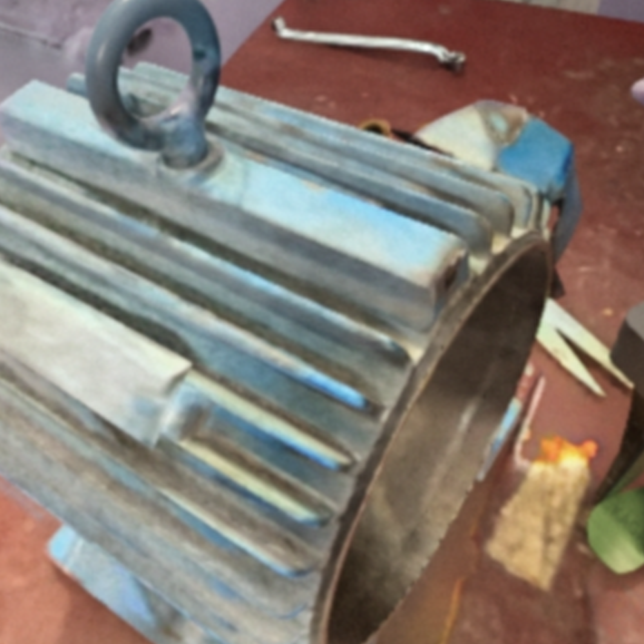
Looking at this photo, what's the depth of point (x=366, y=518)?
Looks like 32.5cm.
What's the z-distance of the blue electric motor housing at pixel (x=177, y=402) from the camera?
Depth: 18.7cm.
Distance of the silver spanner at pixel (x=455, y=63) relative to the blue electric motor housing at pixel (x=177, y=402)?
Estimated: 52.8cm.
Say how far point (x=137, y=384) is from point (x=498, y=475).
Best guess: 25.7cm.
Checking: how far is the silver spanner at pixel (x=455, y=63) from my camera right now?
I'd say 62.4cm.
Estimate how far from the lens point (x=518, y=70) is.
Estimated at 62.4cm.
